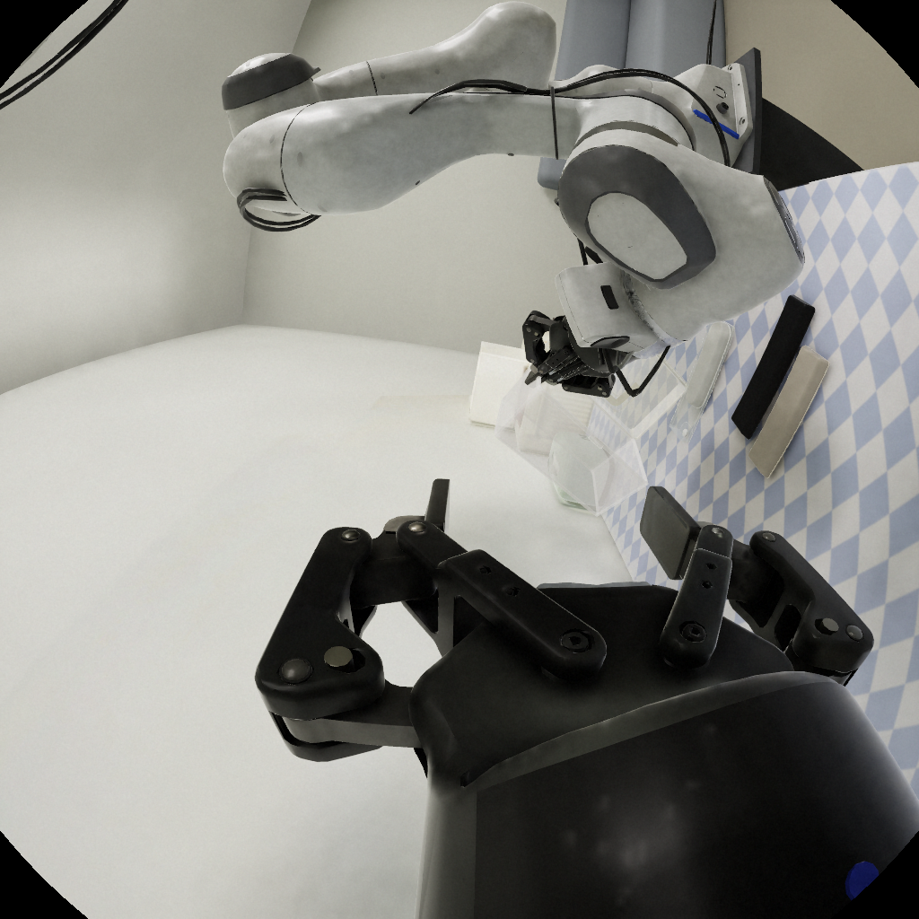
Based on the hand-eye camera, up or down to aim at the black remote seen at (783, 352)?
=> up
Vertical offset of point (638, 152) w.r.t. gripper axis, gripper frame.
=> up: 0.177 m
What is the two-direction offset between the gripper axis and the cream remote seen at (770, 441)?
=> right: 0.272 m; down: 0.027 m
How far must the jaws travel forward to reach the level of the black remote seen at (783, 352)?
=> 0.193 m
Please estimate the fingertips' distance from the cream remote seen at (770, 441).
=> 0.324 m
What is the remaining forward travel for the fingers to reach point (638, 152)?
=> 0.073 m
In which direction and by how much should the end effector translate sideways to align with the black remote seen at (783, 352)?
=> right: 0.288 m
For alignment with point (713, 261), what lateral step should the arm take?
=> right: 0.124 m
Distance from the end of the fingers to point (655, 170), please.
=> 0.195 m
